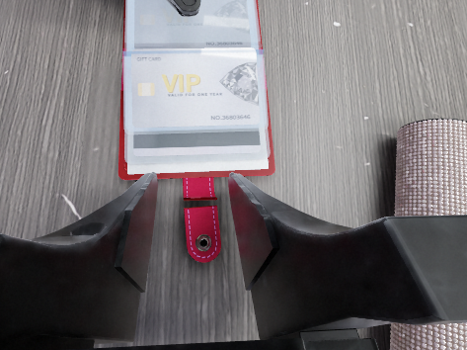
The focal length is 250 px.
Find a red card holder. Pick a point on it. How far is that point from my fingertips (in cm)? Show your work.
Where the fingertips would meet: pixel (191, 170), depth ≈ 14.2 cm
Red card holder: pixel (218, 107), depth ≈ 17.0 cm
Ahead = object depth − fingertip depth = 17.0 − 14.2 = 2.8 cm
Right of the fingertips ≈ 1.7 cm
Down from the fingertips ≈ -4.1 cm
Straight-line distance = √(ahead² + right² + down²) = √(2.8² + 1.7² + (-4.1)²) = 5.2 cm
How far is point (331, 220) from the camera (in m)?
0.169
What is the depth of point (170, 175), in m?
0.167
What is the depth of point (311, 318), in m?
0.060
